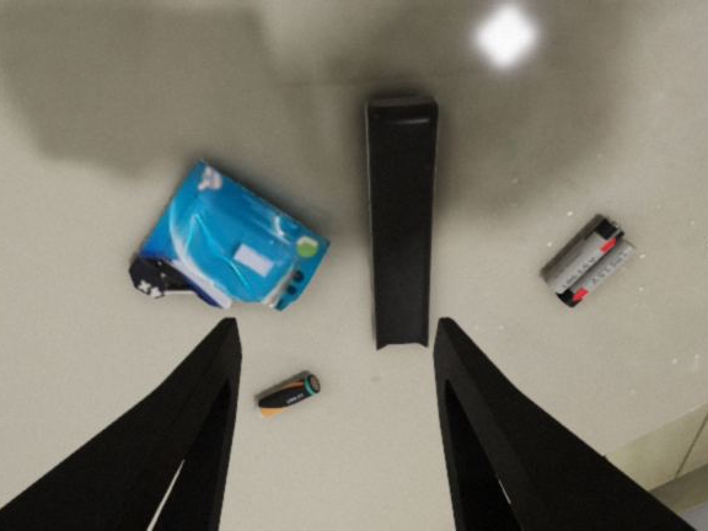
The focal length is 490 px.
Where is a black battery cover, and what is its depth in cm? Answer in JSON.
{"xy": [390, 155], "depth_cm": 24.3}
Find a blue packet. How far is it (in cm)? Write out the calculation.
Location: (282, 255)
Edge pixels: (159, 218), (291, 302)
Size in pixels = sqrt((291 - 159)**2 + (302 - 218)**2) = 156 px
Physical size ~ 8.8 cm
Depth = focal length * physical size / size in pixels = 490 * 8.8 / 156 = 27.6 cm
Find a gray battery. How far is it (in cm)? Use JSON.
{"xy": [595, 237], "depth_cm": 27.6}
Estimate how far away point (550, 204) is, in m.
0.277
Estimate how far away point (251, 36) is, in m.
0.229
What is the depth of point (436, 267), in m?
0.300
